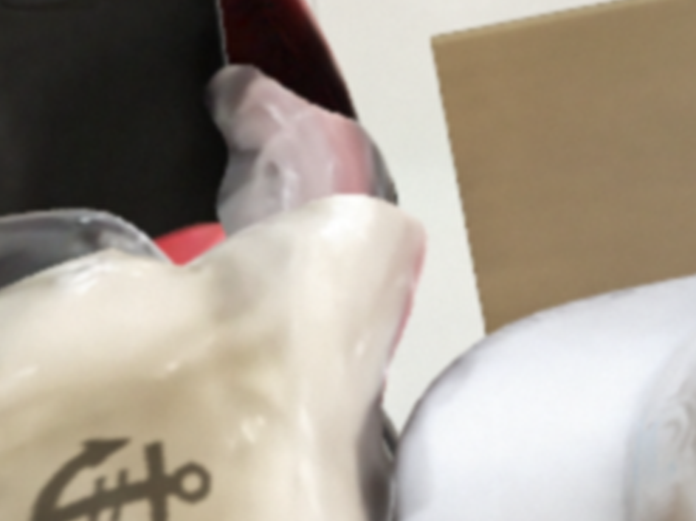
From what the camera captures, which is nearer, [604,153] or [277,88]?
[277,88]

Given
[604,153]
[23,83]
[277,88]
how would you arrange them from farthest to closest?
[23,83] > [604,153] > [277,88]

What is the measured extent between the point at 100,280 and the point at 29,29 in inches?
10.35

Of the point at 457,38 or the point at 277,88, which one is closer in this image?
the point at 277,88

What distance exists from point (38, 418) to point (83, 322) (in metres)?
0.032

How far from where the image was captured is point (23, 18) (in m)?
0.848

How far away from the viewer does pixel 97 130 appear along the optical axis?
821 mm

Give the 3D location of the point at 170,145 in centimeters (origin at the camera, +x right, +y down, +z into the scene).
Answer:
(-6.4, -4.2, 81.1)

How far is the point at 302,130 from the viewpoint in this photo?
0.681m

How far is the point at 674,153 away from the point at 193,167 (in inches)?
6.76

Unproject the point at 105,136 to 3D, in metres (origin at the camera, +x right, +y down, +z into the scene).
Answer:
(-0.088, -0.045, 0.819)

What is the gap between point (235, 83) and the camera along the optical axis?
0.692 metres

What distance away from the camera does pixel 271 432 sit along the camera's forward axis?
59.1cm

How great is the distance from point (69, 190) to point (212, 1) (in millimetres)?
90

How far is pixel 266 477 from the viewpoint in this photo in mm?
582

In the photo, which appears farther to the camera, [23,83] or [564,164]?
[23,83]

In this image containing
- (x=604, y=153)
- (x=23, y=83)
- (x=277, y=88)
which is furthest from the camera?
(x=23, y=83)

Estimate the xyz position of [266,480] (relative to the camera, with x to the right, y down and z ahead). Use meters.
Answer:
(-0.021, 0.057, 0.582)

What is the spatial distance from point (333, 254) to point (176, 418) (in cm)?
7.7

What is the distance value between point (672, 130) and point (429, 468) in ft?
0.631

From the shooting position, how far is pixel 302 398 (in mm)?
604

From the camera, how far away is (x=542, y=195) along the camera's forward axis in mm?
777

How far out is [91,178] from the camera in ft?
2.668
